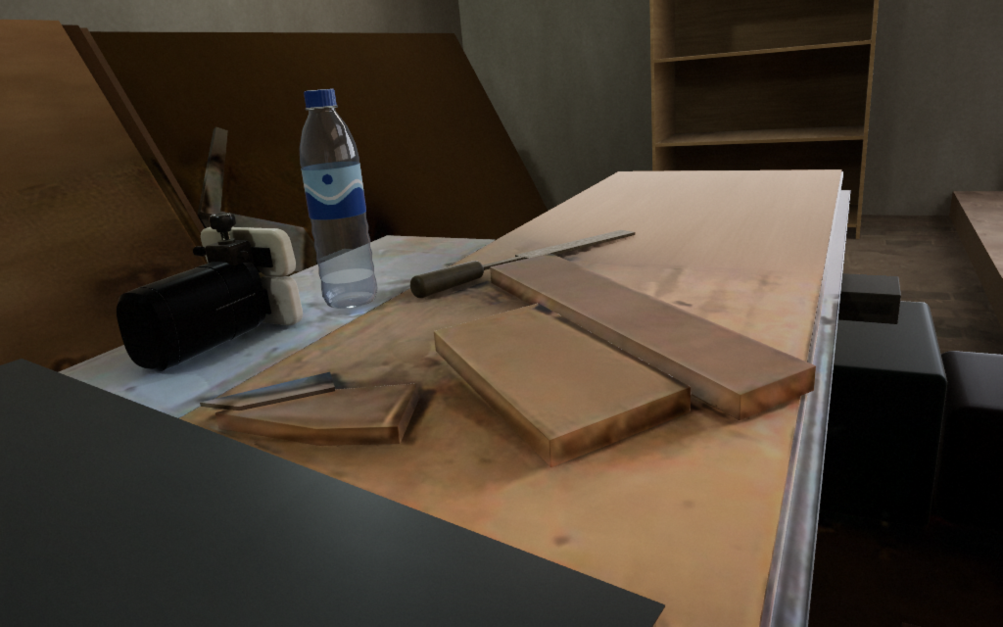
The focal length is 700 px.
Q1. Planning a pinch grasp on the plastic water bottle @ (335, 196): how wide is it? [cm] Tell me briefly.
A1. roughly 5.8 centimeters

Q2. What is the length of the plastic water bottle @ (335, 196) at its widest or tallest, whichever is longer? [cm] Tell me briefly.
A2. Best guess, 20.3 centimeters.

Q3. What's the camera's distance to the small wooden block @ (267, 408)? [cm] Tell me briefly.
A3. Its depth is about 50.5 centimeters.

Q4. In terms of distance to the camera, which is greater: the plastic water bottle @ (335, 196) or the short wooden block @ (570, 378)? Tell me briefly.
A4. That's the plastic water bottle.

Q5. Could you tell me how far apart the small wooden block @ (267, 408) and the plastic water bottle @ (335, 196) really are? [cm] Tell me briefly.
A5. Straight line: 27.0 centimeters.

